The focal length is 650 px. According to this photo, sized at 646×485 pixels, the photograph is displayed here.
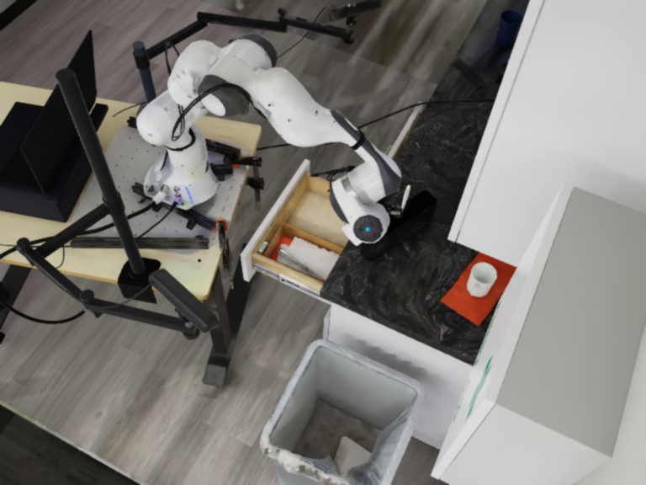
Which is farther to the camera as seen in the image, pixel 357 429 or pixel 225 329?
pixel 225 329

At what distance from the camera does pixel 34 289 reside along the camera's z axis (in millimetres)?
2836

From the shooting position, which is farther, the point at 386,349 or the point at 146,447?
the point at 146,447

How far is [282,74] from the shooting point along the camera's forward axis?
1395 millimetres

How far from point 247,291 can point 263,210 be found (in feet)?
1.648

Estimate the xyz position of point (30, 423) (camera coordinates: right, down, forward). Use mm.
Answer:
(-1135, 700, 2516)

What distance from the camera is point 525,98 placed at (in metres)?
1.069

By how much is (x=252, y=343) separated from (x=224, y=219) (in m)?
0.911

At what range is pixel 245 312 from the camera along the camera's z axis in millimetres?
2804

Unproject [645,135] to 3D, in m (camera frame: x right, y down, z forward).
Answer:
(0.507, -0.167, 1.019)

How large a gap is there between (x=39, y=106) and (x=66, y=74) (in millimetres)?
849

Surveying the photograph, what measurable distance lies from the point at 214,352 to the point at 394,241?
1021 millimetres

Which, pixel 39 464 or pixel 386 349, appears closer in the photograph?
pixel 386 349

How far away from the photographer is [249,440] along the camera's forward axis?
250.5cm

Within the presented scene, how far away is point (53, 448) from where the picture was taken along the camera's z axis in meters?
2.466

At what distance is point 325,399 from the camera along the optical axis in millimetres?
2310

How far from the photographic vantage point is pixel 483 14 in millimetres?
2605
